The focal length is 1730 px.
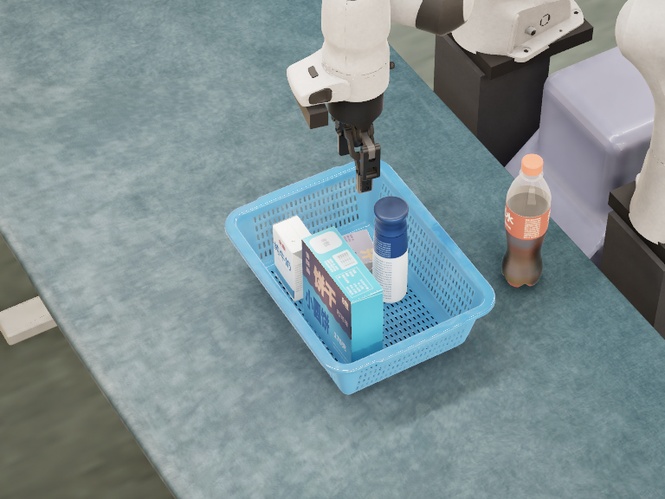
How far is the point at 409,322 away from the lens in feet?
8.107

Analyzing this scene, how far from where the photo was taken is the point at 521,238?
2.436 meters

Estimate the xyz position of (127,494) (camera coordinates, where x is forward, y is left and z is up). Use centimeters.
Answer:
(315.3, 37.4, -44.7)

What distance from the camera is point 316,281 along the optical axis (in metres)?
2.372

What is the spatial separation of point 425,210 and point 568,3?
58.0 centimetres

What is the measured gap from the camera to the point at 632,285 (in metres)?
2.644

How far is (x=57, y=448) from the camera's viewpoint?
10.583 ft

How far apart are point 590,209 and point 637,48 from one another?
20.59 inches

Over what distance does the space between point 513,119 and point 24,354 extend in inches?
43.05

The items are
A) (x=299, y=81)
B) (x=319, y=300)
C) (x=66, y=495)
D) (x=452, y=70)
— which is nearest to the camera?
(x=299, y=81)

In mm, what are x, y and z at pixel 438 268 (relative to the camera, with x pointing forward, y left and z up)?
(2464, -151, -27)

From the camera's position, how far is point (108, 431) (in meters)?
3.250

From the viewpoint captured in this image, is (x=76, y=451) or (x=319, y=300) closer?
(x=319, y=300)

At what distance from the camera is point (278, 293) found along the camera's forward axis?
237.7 cm

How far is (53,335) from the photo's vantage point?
3414 millimetres

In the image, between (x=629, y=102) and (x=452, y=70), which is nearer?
(x=629, y=102)

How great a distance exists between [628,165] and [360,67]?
2.265 feet
